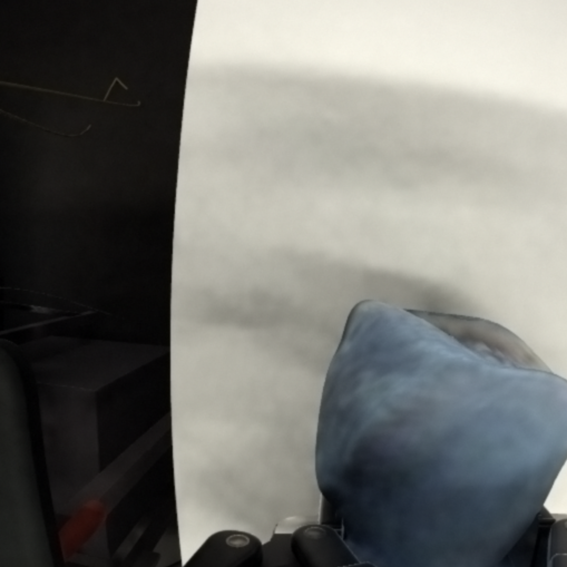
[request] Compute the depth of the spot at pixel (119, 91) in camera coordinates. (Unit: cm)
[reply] Close to 124.1 centimeters.
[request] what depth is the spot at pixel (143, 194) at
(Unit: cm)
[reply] Close to 124.1 centimeters.
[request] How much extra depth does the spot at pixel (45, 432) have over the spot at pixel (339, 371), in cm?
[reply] 68.7 centimeters more distance.
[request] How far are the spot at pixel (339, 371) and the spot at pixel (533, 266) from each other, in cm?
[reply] Somewhere around 12.6 centimeters.
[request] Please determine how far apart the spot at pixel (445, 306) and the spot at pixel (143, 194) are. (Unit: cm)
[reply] Estimated: 114.7 centimeters.
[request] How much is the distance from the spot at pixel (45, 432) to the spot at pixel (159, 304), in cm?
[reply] Approximately 49.4 centimeters.
